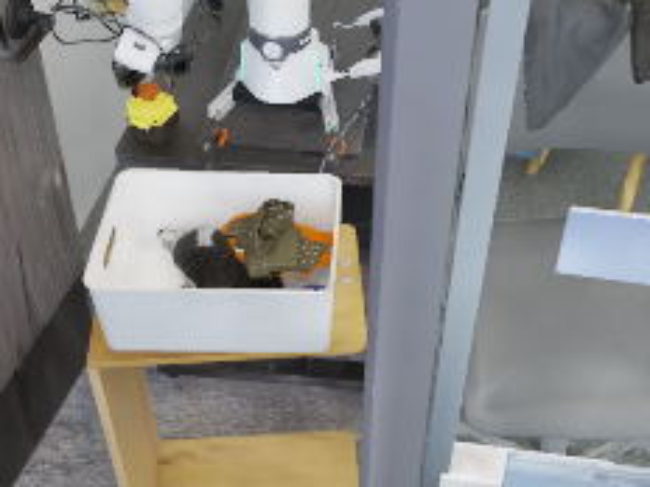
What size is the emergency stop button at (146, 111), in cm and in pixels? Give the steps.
Actual size ~ 10.3 cm
Edge pixels: (129, 98), (173, 133)
Size in the image = sqrt((173 - 129)**2 + (133 - 98)**2) = 56 px
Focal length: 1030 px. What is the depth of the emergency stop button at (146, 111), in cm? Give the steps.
Distance = focal length * actual size / size in the image = 1030 * 10.3 / 56 = 189.4 cm
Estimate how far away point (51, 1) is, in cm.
244.2
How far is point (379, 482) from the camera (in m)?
1.01
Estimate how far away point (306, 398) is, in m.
2.50
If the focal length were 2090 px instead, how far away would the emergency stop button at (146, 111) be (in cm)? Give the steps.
Distance = focal length * actual size / size in the image = 2090 * 10.3 / 56 = 384.4 cm
